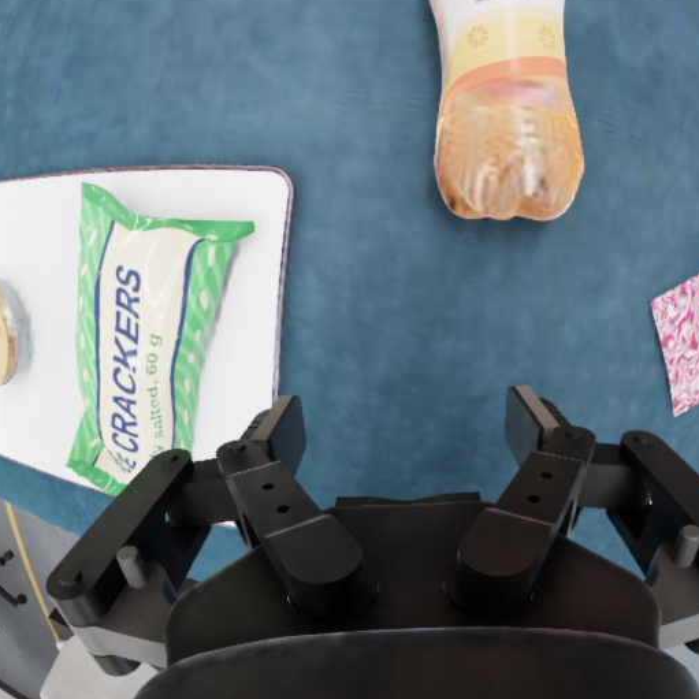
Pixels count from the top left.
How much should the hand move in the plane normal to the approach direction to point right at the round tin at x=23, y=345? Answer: 251 mm left, then 10 mm up
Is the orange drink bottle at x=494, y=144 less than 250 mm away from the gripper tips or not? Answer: Yes
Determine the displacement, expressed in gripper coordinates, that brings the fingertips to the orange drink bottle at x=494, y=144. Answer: 32 mm right, then 98 mm up, then 15 mm forward
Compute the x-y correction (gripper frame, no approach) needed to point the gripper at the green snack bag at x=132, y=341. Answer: 131 mm left, then 19 mm up
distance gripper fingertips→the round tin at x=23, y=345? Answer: Around 259 mm
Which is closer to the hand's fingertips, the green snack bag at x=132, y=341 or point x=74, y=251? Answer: The green snack bag at x=132, y=341
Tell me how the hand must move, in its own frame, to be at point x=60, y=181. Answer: 207 mm left, then 112 mm up, then 72 mm forward
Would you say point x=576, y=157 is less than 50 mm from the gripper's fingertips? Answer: No
